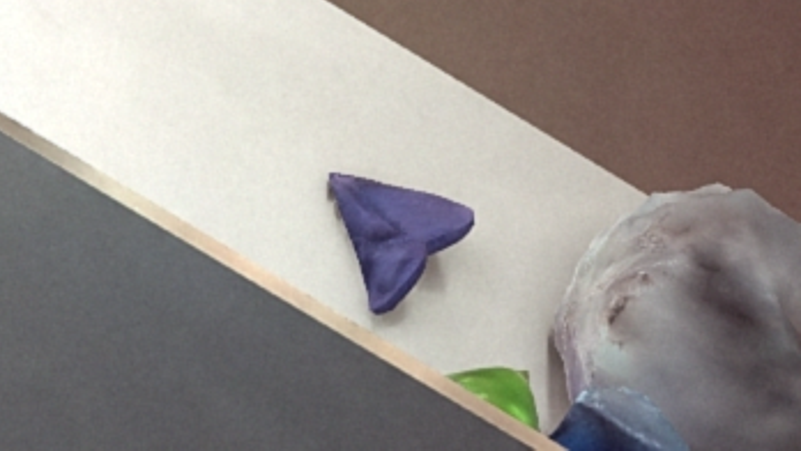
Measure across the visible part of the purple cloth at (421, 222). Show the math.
Physical span ≈ 8.2 cm
Endpoints: (352, 244), (469, 208)
Span in the image = √((469 − 352)² + (244 − 208)²) = 122 px
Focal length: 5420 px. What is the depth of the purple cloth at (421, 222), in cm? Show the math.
Distance from the camera = focal length × physical span / span in the image = 5420 × 8.2 / 122 = 364.3 cm
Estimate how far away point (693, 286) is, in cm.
358.1
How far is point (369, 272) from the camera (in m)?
3.63
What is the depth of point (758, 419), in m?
3.59
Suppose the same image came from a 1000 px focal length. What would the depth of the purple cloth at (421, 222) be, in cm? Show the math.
Distance from the camera = focal length × physical span / span in the image = 1000 × 8.2 / 122 = 67.2 cm
